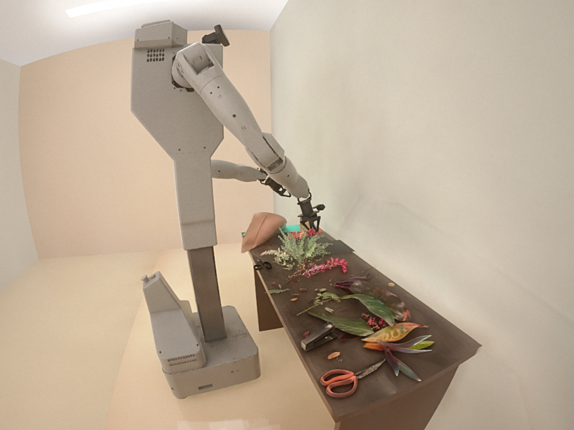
- Depth estimate for the pinkish brown folded sheet at pixel (258, 228), please.
- Roughly 141.0 cm from the viewpoint.
- which is deeper the green leaf at pixel (372, 306) or the black stapler at pixel (316, 339)
- The green leaf.
- Estimate the camera's range to the orange handled scissors at pixel (331, 382).
- The depth is 52.0 cm.
- Compute the depth of the green foliage at pixel (308, 250) in camera coordinates.
- Around 110.7 cm.
- Looking at this photo, what's the depth of the spot at (235, 383)?
- Somewhere near 120.2 cm.
- Along the viewing direction, how far away is the spot at (223, 311)?
- Close to 157.1 cm.
- How far is the spot at (184, 241) from me, looking through this camera?
- Maybe 110.8 cm.
